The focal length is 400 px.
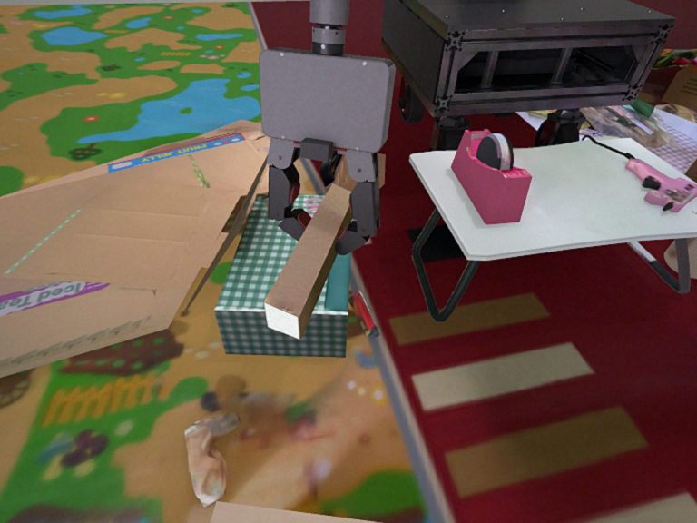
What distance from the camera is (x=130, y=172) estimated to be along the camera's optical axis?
3.618 ft

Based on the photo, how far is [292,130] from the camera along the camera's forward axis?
564mm

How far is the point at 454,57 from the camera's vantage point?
2.720 ft

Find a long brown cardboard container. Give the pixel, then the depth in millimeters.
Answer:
(291,295), 543 millimeters

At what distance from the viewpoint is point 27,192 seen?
1028mm

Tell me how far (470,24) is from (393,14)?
396 millimetres

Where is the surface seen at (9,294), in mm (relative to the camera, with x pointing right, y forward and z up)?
(-673, 797, -66)

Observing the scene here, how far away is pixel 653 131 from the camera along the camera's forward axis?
1.230m

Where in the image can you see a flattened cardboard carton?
[86,225]

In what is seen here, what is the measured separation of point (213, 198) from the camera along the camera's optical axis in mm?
1025

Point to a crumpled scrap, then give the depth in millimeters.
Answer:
(210, 458), 560 millimeters

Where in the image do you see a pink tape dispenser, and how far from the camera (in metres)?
(494, 159), 0.640 metres

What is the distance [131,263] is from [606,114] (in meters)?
1.446

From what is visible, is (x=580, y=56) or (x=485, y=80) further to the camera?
(x=580, y=56)

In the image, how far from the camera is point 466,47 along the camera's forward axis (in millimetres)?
819

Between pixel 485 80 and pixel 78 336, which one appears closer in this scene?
pixel 78 336

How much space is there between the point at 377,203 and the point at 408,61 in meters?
0.594

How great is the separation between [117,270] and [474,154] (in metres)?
0.751

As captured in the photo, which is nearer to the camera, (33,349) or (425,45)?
(33,349)

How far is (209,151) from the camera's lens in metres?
1.194

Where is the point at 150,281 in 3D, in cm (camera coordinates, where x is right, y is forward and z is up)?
(-40.4, 81.7, -4.0)

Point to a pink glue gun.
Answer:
[672, 197]
